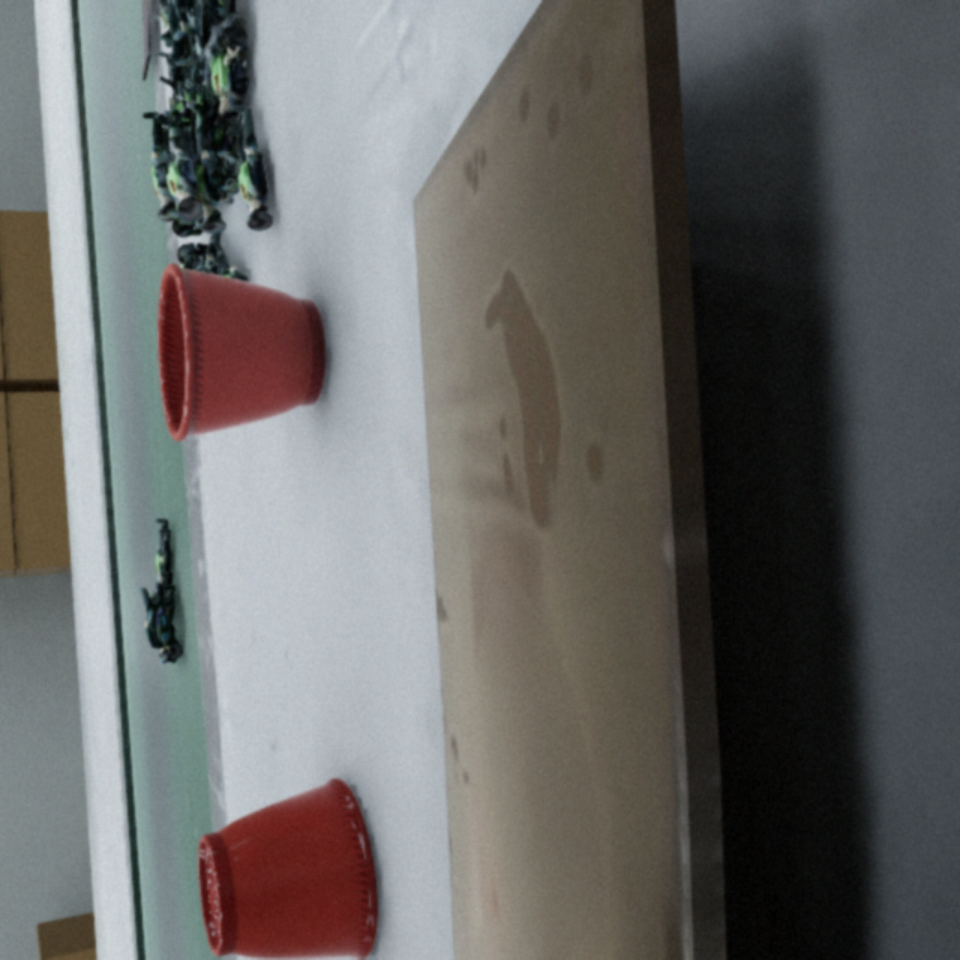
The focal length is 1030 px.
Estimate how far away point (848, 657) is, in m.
0.092
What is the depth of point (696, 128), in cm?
10.7
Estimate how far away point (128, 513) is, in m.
0.645
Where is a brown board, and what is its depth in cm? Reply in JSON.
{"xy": [569, 168], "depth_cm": 9.3}
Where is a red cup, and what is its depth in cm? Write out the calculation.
Position in the image: (236, 324)
Opposite edges: (241, 280), (241, 425)
Apparent size = 425 - 280 = 145 px
Physical size ≈ 3.1 cm
Depth = focal length · physical size / apparent size = 1030 · 3.1 / 145 = 22.0 cm
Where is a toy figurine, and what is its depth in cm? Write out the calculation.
Position in the image: (204, 176)
Opposite edges: (189, 102), (217, 233)
Apparent size = √((217 - 189)² + (233 - 102)²) = 134 px
Physical size ≈ 3.7 cm
Depth = focal length · physical size / apparent size = 1030 · 3.7 / 134 = 28.4 cm
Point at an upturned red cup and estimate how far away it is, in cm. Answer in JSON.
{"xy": [314, 887], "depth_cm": 21.2}
